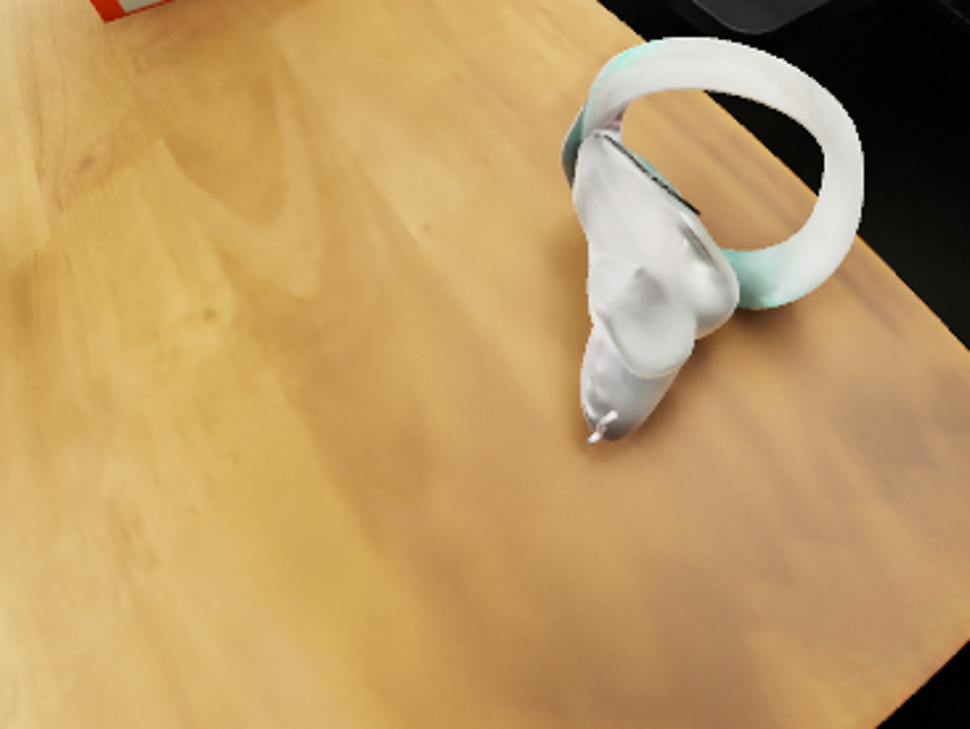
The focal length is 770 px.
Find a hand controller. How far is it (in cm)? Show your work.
Location: (695, 290)
Edges: (588, 244), (858, 223)
Span in the image = sqrt((858 - 588)^2 + (244 - 223)^2) = 271 px
Real span: about 8.5 cm
Distance from the camera = focal length * real span / span in the image = 770 * 8.5 / 271 = 24.2 cm
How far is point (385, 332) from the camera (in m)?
0.288
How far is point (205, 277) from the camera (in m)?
0.305
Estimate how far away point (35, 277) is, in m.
0.314
